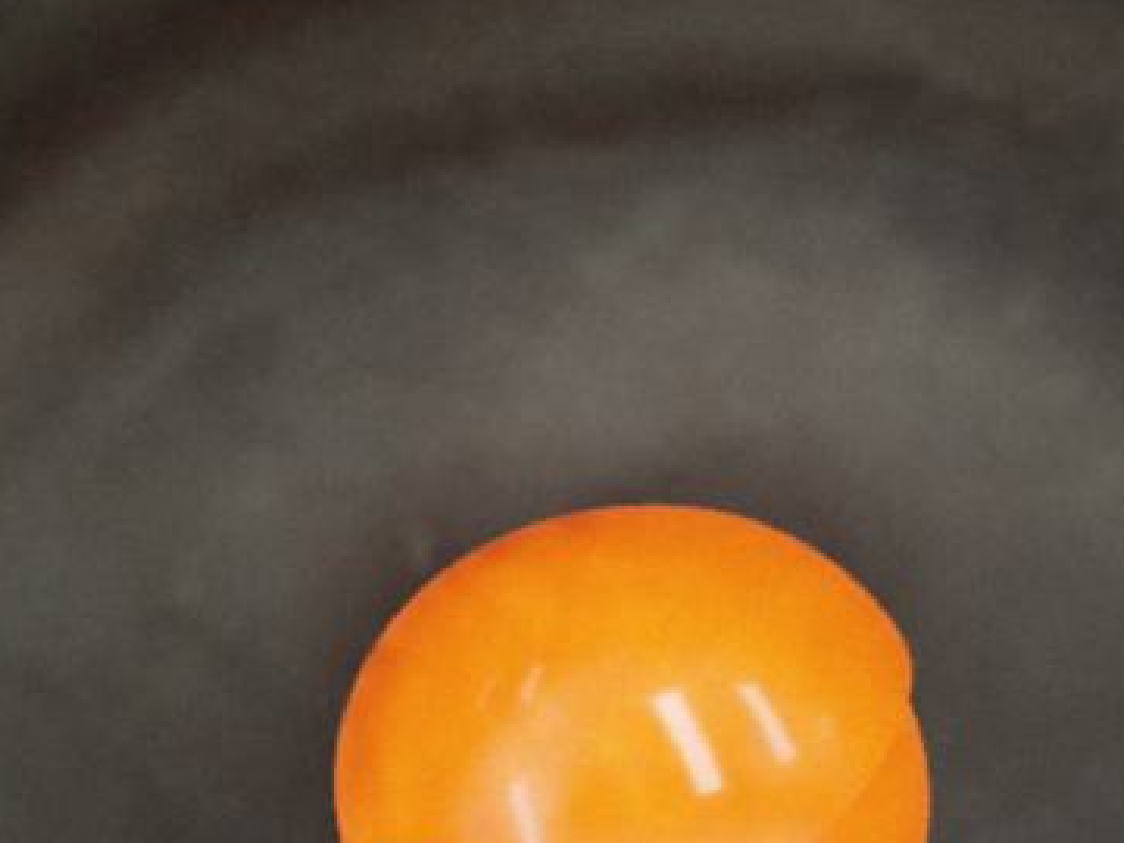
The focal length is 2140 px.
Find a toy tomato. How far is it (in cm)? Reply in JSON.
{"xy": [666, 725], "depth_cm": 18.2}
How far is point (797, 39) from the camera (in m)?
0.210
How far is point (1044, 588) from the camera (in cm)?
22.7
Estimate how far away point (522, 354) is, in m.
0.223
